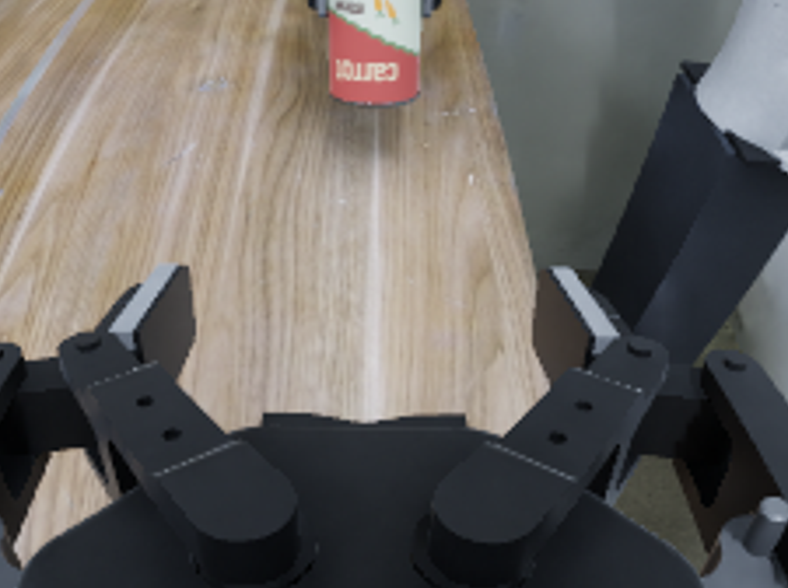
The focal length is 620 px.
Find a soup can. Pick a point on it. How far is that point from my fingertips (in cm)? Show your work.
Where the fingertips would meet: at (364, 291), depth ≈ 15.7 cm
Soup can: at (362, 22), depth ≈ 38.5 cm
Ahead = object depth - fingertip depth = 38.5 - 15.7 = 22.8 cm
Right of the fingertips ≈ 0.6 cm
Down from the fingertips ≈ -16.2 cm
Total distance = sqrt(ahead^2 + right^2 + down^2) = sqrt(22.8^2 + 0.6^2 + (-16.2)^2) = 28.0 cm
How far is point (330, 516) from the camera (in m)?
0.07
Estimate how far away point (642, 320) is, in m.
0.72
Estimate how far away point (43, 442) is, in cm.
10.4
